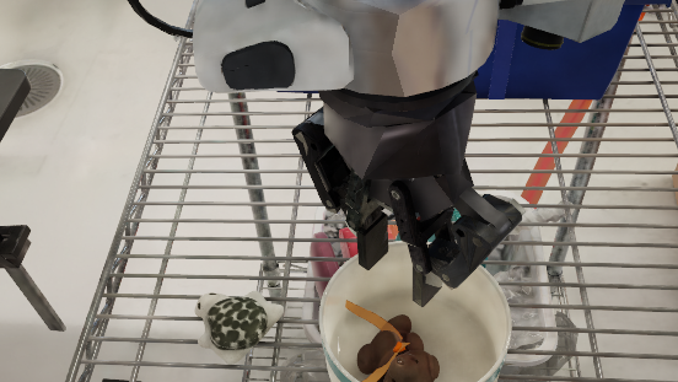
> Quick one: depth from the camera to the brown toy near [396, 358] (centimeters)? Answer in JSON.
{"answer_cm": 48.6}
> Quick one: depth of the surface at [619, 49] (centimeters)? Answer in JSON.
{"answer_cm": 64.2}
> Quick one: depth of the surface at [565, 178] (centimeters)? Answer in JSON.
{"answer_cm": 160.6}
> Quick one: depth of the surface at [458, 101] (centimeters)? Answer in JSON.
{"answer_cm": 32.8}
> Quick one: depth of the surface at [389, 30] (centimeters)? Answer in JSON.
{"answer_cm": 27.3}
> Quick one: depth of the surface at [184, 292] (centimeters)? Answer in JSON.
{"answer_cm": 144.0}
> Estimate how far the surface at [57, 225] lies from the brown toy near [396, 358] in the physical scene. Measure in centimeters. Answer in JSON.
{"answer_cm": 128.1}
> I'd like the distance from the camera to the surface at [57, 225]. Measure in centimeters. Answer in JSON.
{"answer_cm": 158.0}
